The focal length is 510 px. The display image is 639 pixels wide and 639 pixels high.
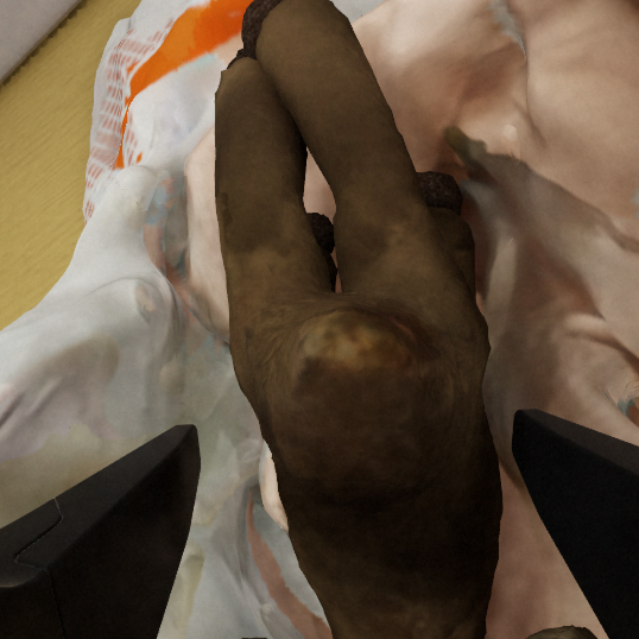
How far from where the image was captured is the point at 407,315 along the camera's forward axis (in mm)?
89

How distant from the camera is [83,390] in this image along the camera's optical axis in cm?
13.6

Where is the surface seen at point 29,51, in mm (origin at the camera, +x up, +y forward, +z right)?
(149, 285, -162)

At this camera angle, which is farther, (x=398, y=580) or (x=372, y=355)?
(x=398, y=580)

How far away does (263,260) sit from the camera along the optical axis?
105 mm

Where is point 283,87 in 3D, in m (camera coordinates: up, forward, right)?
(0.055, 0.122, -0.009)

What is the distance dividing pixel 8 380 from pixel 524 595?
0.141 m

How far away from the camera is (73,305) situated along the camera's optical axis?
0.143m

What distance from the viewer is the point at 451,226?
142 mm

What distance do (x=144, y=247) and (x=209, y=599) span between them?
11.7cm

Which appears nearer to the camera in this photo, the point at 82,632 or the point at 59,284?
the point at 82,632

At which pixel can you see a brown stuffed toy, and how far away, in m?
[422,577], 0.106 m

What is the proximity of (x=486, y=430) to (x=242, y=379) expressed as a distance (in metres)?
0.051

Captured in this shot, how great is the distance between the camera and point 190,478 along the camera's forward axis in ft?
0.322

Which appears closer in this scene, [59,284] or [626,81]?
[626,81]

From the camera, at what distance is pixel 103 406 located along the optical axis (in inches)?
5.56

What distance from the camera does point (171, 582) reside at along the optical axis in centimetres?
8.7
